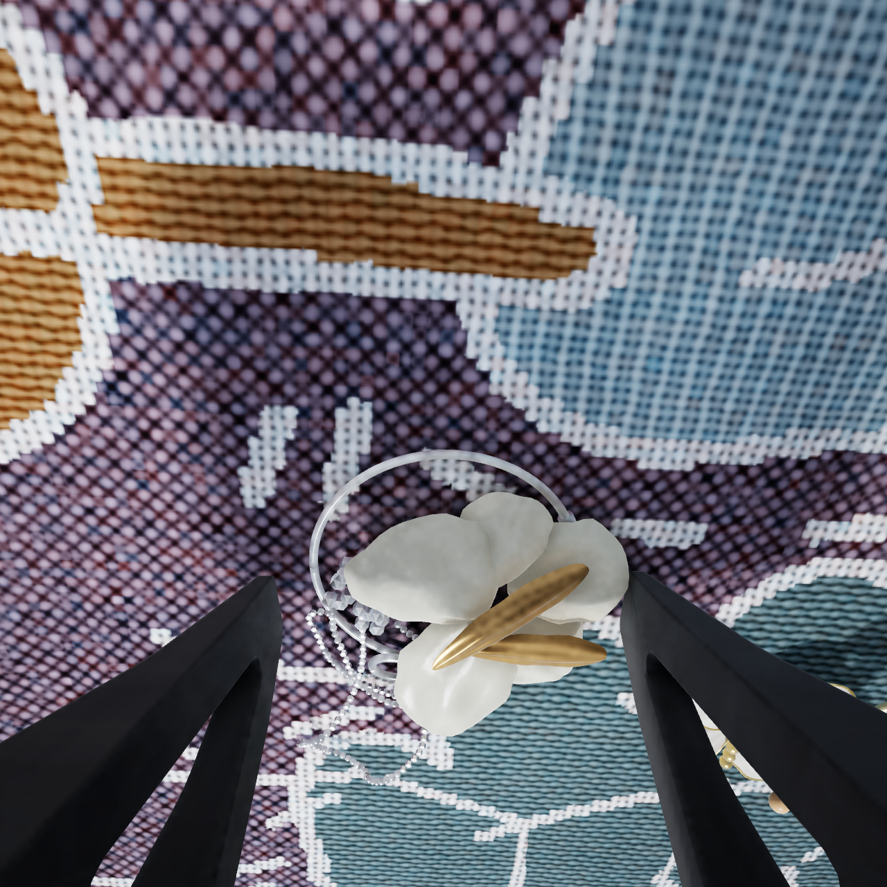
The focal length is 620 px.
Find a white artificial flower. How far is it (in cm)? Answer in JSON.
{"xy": [580, 581], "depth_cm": 10.5}
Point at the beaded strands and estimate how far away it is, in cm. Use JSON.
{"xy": [365, 611], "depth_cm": 12.1}
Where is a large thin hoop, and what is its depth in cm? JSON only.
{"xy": [362, 476], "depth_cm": 10.9}
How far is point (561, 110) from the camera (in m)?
0.084
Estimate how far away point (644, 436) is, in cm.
10.9
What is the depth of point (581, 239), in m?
0.092
